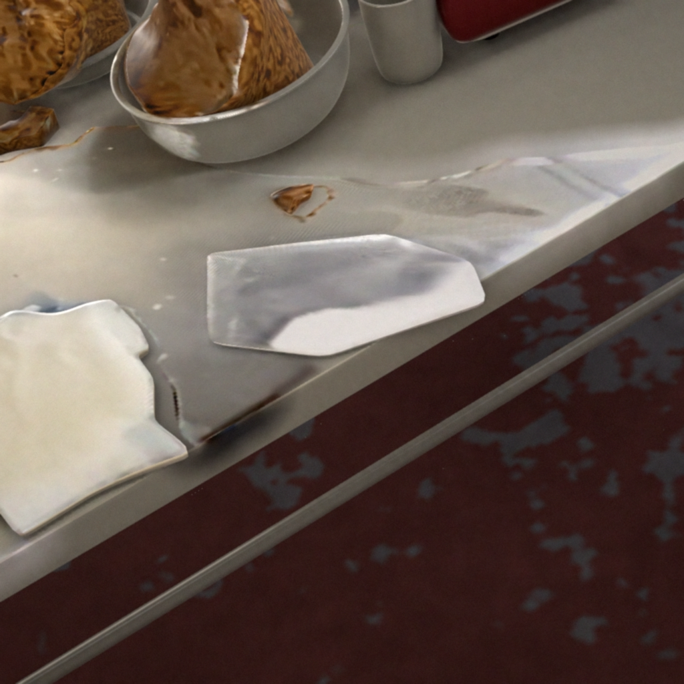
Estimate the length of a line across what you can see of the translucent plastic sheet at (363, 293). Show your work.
Actual size ≈ 24.0 cm
Opposite edges: (207, 311), (479, 280)
Apparent size = √((479 - 207)² + (311 - 280)²) = 274 px
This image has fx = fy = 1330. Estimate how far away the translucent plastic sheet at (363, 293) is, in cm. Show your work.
Distance from the camera = focal length · actual size / apparent size = 1330 · 24.0 / 274 = 116.5 cm
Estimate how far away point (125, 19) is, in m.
1.50
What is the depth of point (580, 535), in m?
1.93
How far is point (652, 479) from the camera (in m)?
1.96
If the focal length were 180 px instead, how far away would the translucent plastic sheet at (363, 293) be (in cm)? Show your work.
Distance from the camera = focal length · actual size / apparent size = 180 · 24.0 / 274 = 15.8 cm
